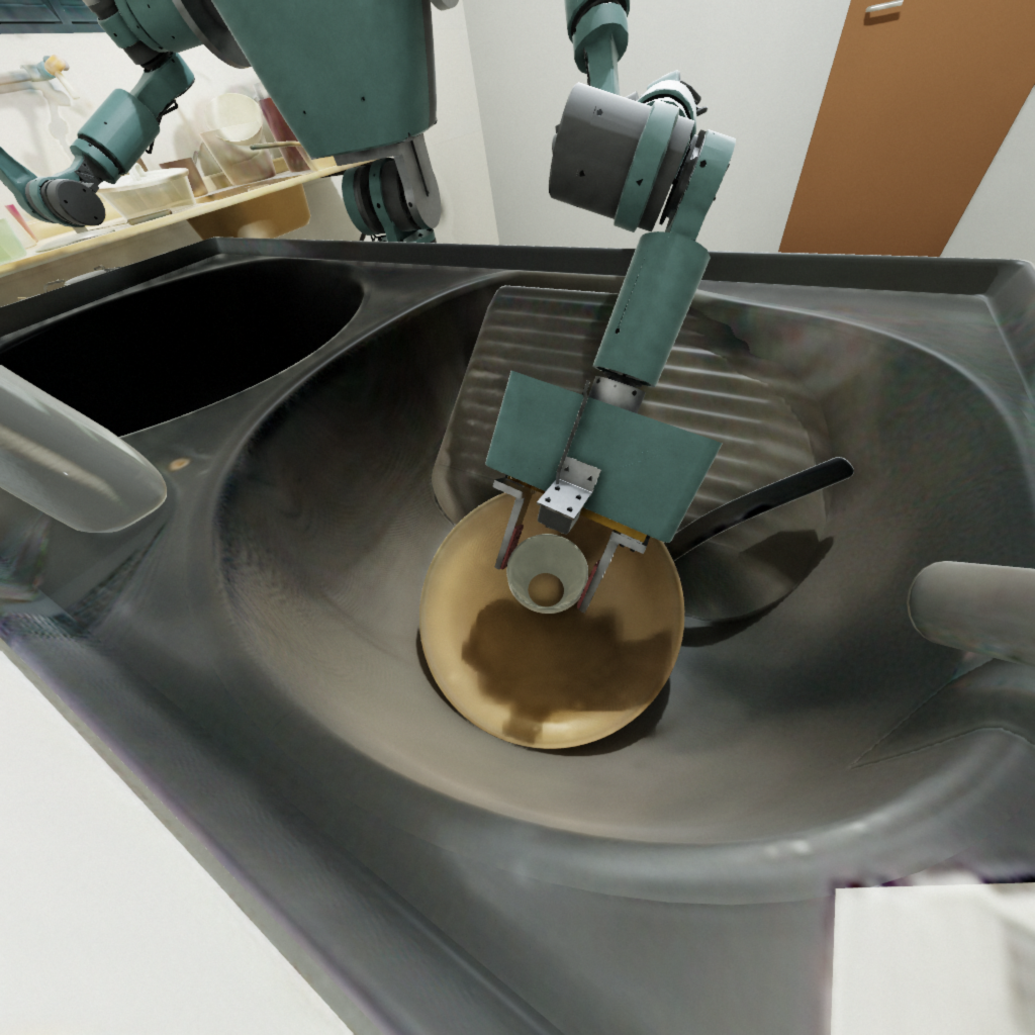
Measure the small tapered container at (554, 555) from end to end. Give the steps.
Physical size: about 7.0 cm
Edges: (547, 533), (547, 613)
Size in the image = 613 - 533 = 80 px
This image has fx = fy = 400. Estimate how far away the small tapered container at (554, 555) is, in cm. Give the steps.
Depth = focal length * physical size / size in the image = 400 * 7.0 / 80 = 35.0 cm
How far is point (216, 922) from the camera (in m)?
0.107
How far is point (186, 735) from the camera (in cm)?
15.8
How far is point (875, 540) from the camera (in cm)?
29.4
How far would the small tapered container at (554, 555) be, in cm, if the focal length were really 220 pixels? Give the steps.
Depth = focal length * physical size / size in the image = 220 * 7.0 / 80 = 19.2 cm
